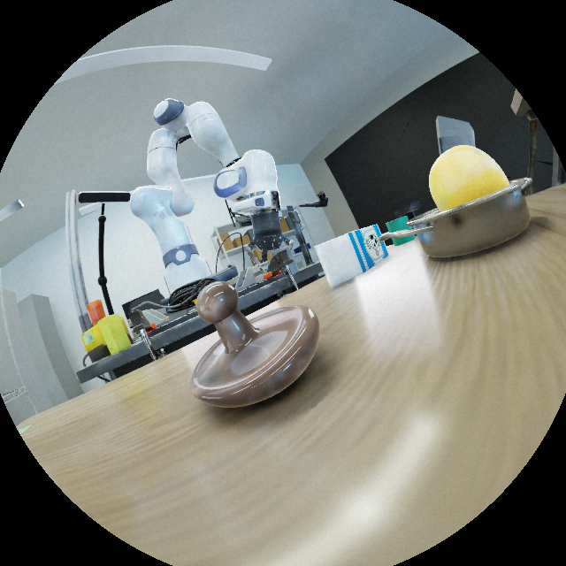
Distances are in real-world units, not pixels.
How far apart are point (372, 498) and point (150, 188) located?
721mm

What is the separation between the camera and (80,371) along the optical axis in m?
0.192

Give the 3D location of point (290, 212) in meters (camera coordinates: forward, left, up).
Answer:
(0.635, -0.024, 0.222)

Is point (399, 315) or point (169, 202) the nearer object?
point (399, 315)

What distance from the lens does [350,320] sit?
86 millimetres

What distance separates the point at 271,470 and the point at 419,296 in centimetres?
7.8

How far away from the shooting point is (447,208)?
0.320 ft

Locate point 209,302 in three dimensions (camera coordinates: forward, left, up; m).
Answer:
(0.055, 0.020, -0.005)

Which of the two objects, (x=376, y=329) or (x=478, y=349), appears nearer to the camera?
(x=478, y=349)

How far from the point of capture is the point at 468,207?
6.7 cm

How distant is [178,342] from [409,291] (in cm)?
38.5

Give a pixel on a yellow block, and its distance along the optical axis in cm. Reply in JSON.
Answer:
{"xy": [114, 336], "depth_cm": 24.0}

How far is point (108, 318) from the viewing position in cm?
24.1

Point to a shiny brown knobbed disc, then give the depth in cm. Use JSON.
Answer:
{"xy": [286, 337], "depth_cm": 5.4}

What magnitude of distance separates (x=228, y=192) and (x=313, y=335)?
0.537 metres

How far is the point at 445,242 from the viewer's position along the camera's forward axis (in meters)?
0.090

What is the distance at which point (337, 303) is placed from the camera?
0.124m

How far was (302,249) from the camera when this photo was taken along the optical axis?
64.5cm

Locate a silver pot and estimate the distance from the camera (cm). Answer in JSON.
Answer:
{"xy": [439, 239], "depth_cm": 9.2}

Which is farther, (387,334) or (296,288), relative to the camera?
(296,288)
